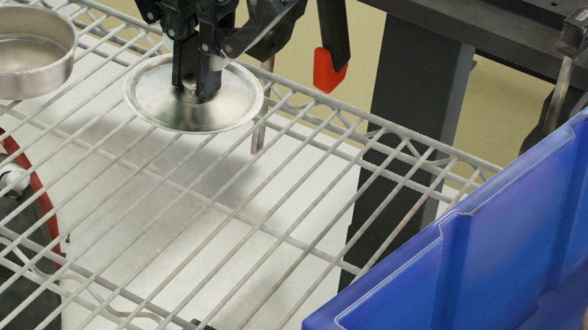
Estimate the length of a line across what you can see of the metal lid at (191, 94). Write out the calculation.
True size ≈ 9.9 cm
Endpoints: (122, 86), (262, 104)
Size in pixels = sqrt((262 - 122)^2 + (104 - 86)^2) = 141 px
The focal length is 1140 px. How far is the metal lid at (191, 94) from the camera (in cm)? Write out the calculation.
Depth = focal length * true size / size in pixels = 1140 * 9.9 / 141 = 80.0 cm
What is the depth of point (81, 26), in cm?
98.0
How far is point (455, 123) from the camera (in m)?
1.130
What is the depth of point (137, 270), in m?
0.735
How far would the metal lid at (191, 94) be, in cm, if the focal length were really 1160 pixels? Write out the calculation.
Depth = focal length * true size / size in pixels = 1160 * 9.9 / 141 = 81.4 cm
